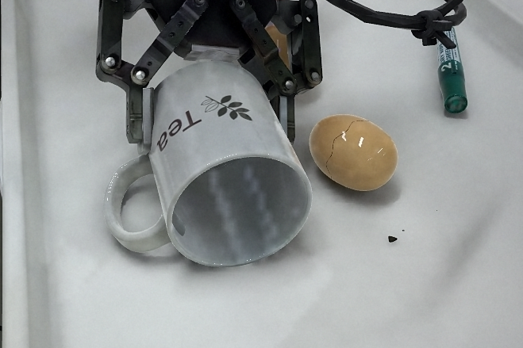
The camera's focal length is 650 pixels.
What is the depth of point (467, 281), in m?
0.368
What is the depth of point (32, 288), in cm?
33.7
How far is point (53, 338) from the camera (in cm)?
33.4
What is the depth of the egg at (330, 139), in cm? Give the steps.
True size ≈ 3.8 cm
Endpoints: (315, 163), (347, 114)
Size in the image = √((347 - 315)² + (163 - 114)²) = 59 px
Distance from the camera = focal length · true size / size in the image = 650 · 3.8 / 59 = 41.9 cm
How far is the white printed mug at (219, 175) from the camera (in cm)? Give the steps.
True size ≈ 11.0 cm
Endpoints: (181, 253), (263, 88)
Size in the image = √((263 - 181)² + (253 - 88)²) = 184 px
Distance from the camera = focal length · true size / size in the image = 650 · 11.0 / 184 = 38.9 cm
